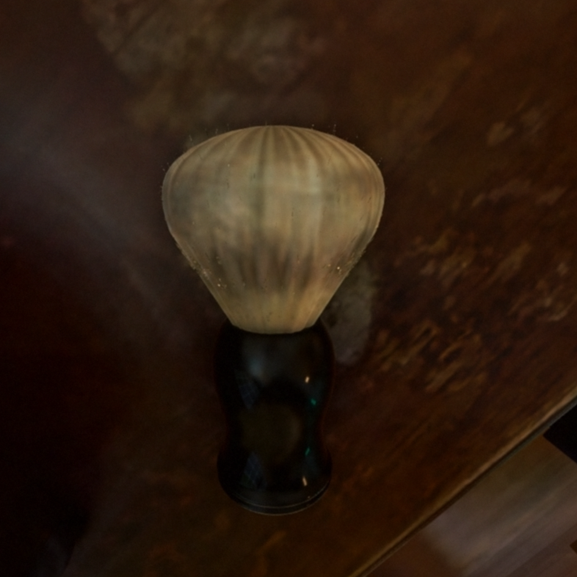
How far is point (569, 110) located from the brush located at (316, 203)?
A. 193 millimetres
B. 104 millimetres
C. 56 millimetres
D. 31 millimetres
B
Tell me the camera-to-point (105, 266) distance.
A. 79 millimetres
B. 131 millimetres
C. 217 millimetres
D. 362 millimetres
B
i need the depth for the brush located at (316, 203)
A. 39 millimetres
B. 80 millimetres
B
